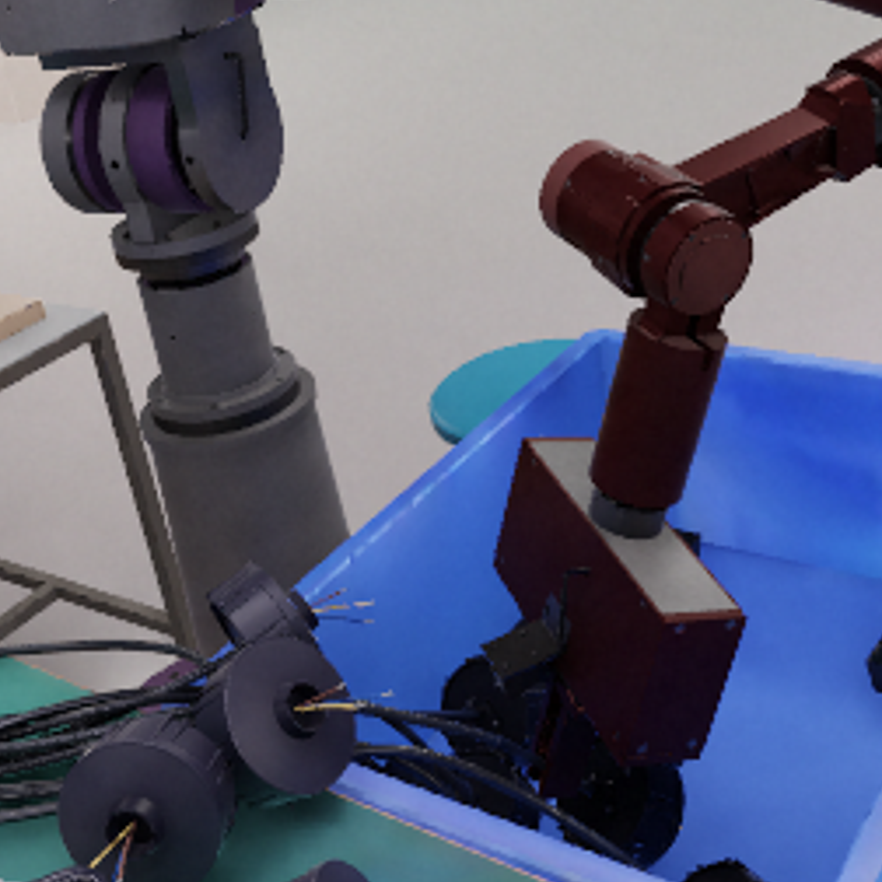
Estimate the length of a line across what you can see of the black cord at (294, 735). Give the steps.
Physical size ≈ 7.3 cm
Edge pixels: (207, 682), (346, 767)
Size in the image = √((346 − 207)² + (767 − 682)²) = 163 px
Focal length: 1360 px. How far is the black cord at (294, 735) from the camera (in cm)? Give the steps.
Distance = focal length × physical size / size in the image = 1360 × 7.3 / 163 = 60.9 cm
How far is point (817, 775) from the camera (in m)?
0.802
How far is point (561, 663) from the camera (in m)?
0.680
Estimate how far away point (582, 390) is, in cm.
100.5
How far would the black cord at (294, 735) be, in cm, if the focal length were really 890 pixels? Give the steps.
Distance = focal length × physical size / size in the image = 890 × 7.3 / 163 = 39.9 cm
